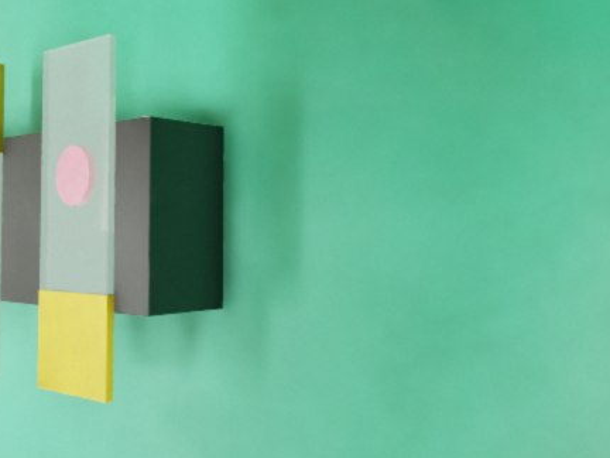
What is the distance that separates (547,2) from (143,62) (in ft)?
0.345

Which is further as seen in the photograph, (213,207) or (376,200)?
(213,207)

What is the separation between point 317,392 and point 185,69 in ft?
0.262

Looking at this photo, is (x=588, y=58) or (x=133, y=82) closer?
(x=588, y=58)

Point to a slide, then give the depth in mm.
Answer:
[78,279], 169 mm

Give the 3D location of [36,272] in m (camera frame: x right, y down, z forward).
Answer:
(-0.062, 0.010, 0.184)

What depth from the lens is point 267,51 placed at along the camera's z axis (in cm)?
16.4

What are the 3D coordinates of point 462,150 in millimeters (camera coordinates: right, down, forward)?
(27, -14, 132)

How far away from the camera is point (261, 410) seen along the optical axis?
6.46 inches

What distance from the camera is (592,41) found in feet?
0.384

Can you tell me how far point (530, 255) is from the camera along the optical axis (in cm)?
12.4

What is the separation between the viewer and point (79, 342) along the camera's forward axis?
16.8 centimetres

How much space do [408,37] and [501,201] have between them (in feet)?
0.117

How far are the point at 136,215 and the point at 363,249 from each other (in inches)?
1.86

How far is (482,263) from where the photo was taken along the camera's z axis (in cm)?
13.0

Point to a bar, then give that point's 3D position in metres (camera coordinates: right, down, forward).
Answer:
(153, 187), at (-0.030, -0.008, 0.157)

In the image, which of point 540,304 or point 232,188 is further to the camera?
point 232,188

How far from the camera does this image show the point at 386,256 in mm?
143

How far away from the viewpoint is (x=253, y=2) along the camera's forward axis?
0.546 ft
